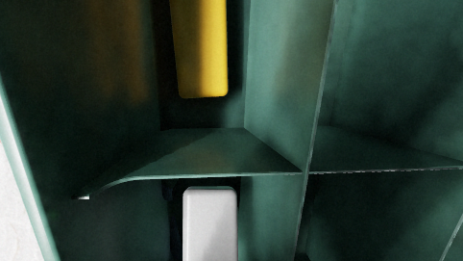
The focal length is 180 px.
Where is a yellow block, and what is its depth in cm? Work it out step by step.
Pixel: (206, 58)
Edges: (171, 13), (226, 10)
Apparent span = sqrt((226 - 171)^2 + (13 - 10)^2) = 55 px
Physical span ≈ 2.4 cm
Distance from the camera = focal length * physical span / apparent span = 180 * 2.4 / 55 = 7.9 cm
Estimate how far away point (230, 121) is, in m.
0.117
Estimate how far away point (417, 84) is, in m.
0.073
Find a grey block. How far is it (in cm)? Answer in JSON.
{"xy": [210, 218], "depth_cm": 7.7}
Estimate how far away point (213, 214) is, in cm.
7.8
